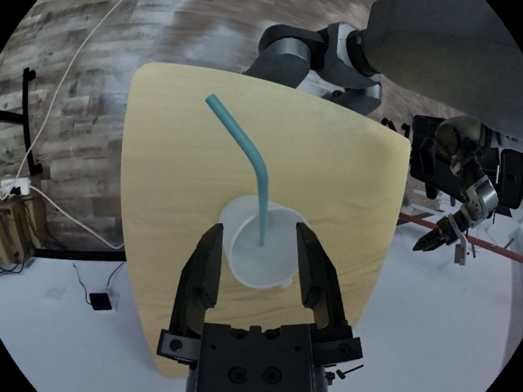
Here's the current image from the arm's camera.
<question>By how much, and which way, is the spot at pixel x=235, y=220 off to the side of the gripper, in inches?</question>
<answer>Roughly 1.0 in to the left.</answer>
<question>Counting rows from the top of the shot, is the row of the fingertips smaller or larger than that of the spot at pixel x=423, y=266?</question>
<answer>The row number is smaller for the fingertips.</answer>
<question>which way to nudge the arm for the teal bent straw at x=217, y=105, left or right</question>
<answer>I'm going with left.</answer>
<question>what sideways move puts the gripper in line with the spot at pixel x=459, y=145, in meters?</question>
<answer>It comes to 0.374 m to the right.</answer>
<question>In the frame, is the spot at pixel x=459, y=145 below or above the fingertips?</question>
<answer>In the frame, the spot at pixel x=459, y=145 is above the fingertips.</answer>
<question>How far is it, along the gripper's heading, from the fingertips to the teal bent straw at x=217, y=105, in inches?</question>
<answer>About 1.2 in along the axis.</answer>
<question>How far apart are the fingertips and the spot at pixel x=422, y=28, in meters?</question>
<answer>Distance is 0.241 m.</answer>
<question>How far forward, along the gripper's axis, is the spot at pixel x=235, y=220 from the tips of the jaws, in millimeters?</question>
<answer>54 mm more.</answer>
